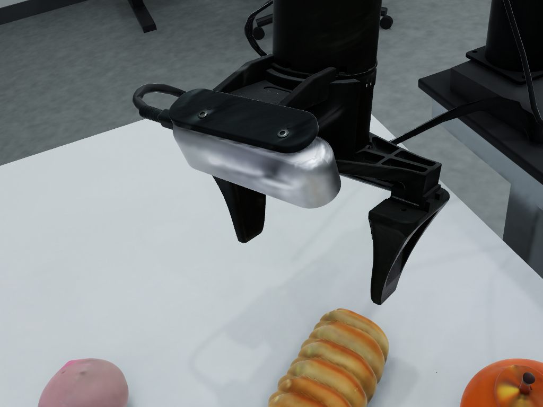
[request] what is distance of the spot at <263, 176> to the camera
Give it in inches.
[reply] 9.9
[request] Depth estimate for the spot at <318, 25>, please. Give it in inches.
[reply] 11.0
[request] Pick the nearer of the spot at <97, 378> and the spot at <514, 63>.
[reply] spot at <97, 378>
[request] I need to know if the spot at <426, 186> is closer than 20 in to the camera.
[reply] Yes.
